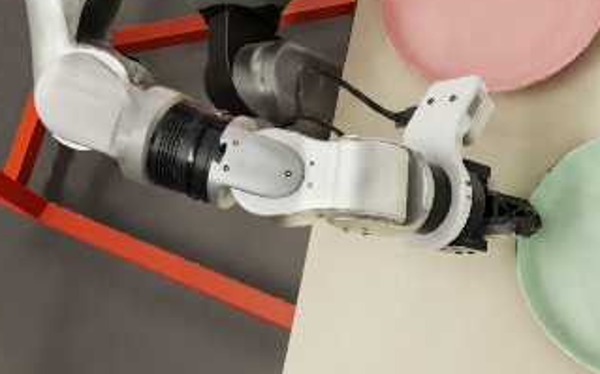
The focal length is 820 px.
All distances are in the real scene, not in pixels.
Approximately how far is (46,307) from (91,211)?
0.698 feet

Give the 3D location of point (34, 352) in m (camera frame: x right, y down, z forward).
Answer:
(-0.522, 0.325, 1.627)

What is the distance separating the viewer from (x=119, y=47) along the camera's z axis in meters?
1.701

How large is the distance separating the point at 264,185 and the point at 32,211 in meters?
1.167

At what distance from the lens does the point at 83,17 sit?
1.767 ft

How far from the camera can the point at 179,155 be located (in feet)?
1.665

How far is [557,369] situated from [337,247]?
0.642 feet

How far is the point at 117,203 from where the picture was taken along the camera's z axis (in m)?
1.703

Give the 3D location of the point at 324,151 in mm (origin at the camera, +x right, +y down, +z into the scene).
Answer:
(15, -22, 494)

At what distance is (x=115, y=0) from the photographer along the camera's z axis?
1.815 ft

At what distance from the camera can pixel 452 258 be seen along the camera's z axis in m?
0.650

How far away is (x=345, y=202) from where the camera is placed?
0.481 meters

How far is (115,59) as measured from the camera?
1.732 feet

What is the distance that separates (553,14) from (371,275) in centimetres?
27.3

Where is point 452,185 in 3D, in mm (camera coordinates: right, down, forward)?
(99, -1, 531)

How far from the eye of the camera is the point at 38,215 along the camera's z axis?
1572mm
